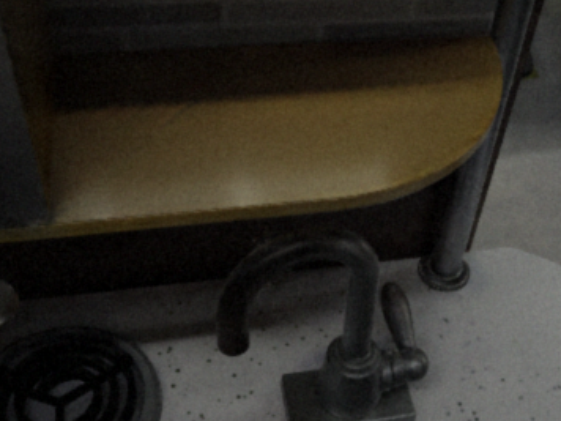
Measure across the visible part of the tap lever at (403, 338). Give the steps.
True size: about 7.6 cm
Edge pixels: (394, 282), (410, 381)
Apparent size = sqrt((410 - 394)^2 + (381 - 282)^2) = 100 px
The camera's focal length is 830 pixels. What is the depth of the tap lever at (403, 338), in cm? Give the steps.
Depth = focal length * true size / apparent size = 830 * 7.6 / 100 = 63.1 cm
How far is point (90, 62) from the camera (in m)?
0.461
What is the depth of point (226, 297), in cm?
45.9
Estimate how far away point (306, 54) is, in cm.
49.0
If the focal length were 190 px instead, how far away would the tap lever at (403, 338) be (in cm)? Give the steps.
Depth = focal length * true size / apparent size = 190 * 7.6 / 100 = 14.4 cm
